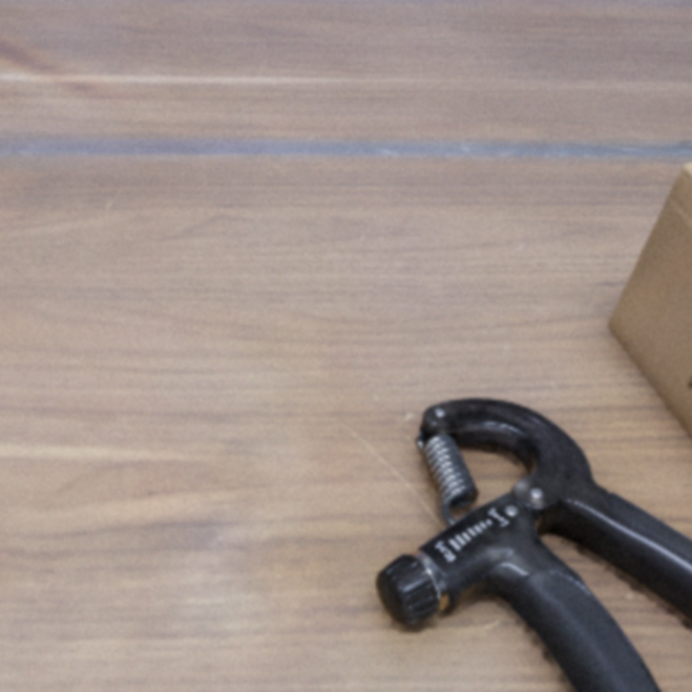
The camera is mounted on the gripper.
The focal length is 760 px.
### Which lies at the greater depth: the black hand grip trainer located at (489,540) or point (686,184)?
Point (686,184) is farther.

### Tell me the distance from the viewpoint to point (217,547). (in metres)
Roughly 0.267 metres from the viewpoint.

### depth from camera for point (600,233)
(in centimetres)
44.3 centimetres or so.

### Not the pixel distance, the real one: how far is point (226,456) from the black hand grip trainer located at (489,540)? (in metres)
My estimate is 0.105 metres.

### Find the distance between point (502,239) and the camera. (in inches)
The camera is 16.9 inches from point (502,239).

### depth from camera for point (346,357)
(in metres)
0.349 metres from the camera.

